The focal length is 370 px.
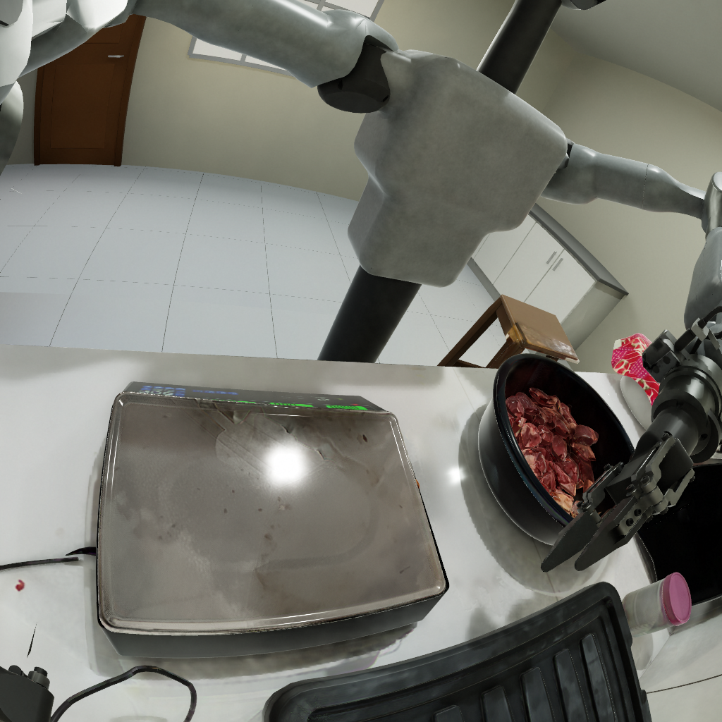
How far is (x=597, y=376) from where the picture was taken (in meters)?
1.012

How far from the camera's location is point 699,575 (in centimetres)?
41.3

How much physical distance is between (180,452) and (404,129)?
1.524 feet

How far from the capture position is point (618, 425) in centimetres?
63.5

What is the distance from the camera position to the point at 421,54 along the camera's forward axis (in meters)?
0.378

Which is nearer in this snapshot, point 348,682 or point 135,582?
point 348,682

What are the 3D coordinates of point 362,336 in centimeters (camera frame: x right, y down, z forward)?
(0.2, -5.0, 75.6)

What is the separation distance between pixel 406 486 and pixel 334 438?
3.73 inches

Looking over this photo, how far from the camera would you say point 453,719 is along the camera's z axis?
0.597 ft

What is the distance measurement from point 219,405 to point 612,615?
0.518 meters

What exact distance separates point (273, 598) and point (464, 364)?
1.643m

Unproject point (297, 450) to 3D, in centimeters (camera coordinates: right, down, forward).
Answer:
(-6.4, 9.1, 35.8)

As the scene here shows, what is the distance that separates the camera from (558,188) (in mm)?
548

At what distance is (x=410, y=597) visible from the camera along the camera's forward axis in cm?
29.7

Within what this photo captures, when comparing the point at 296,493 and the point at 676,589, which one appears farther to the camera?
the point at 676,589

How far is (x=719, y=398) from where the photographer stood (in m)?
0.216

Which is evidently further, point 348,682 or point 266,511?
point 266,511
